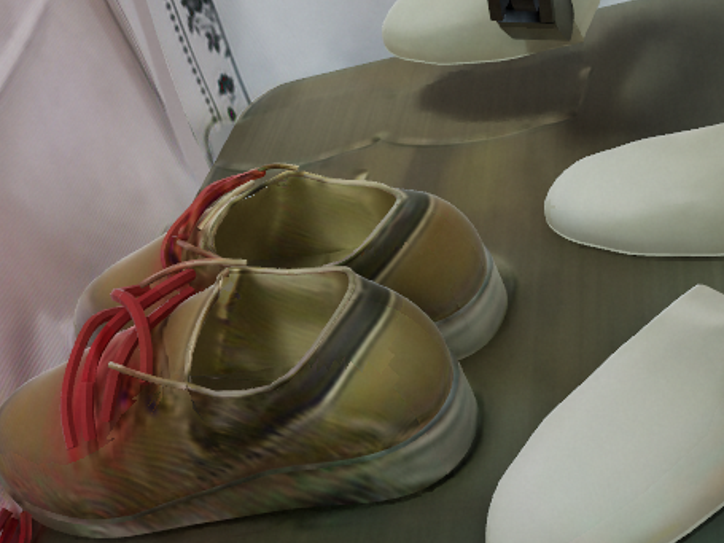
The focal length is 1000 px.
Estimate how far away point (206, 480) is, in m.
0.47
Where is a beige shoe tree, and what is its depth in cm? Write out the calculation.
Position in the image: (654, 441)
Opposite edges: (580, 385), (698, 525)
Span in pixels = √((698 - 580)² + (525 - 385)²) = 183 px
Actual span ≈ 7.0 cm
Depth = focal length · actual span / span in pixels = 1000 · 7.0 / 183 = 38.3 cm
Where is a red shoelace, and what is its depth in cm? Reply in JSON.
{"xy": [70, 445], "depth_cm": 45.1}
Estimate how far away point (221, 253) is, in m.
0.64
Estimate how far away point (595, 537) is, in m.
0.38
